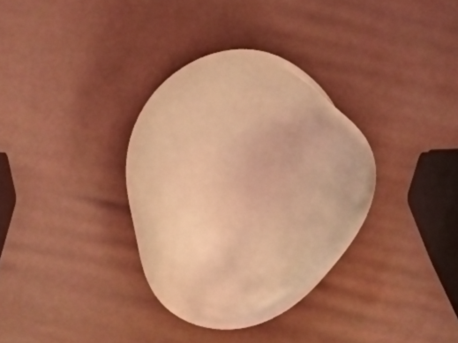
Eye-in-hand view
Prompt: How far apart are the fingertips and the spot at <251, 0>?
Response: approx. 4.0 cm

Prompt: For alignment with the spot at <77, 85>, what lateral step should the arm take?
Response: left 2.7 cm

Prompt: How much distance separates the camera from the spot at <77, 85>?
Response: approx. 13.5 cm

